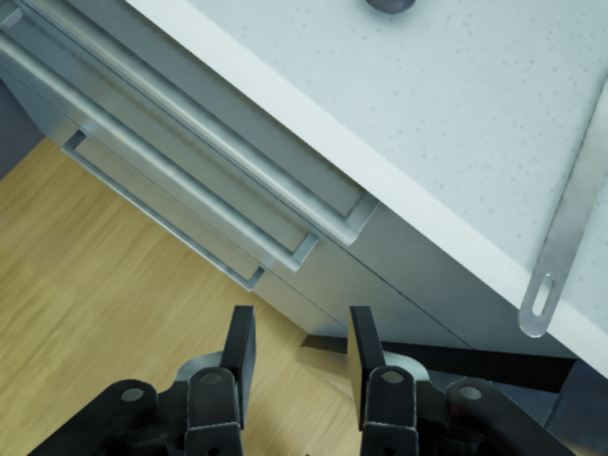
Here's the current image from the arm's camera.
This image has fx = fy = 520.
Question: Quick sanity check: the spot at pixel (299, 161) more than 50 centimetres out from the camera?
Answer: No.

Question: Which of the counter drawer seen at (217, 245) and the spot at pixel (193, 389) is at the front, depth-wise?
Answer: The spot at pixel (193, 389).

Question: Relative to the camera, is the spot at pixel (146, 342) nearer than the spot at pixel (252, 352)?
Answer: No.

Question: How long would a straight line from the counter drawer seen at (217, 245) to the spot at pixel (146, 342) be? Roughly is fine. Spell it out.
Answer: Thirty-four centimetres.

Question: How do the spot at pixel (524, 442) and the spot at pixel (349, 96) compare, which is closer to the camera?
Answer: The spot at pixel (524, 442).

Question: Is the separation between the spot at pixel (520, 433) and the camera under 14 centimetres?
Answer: Yes.

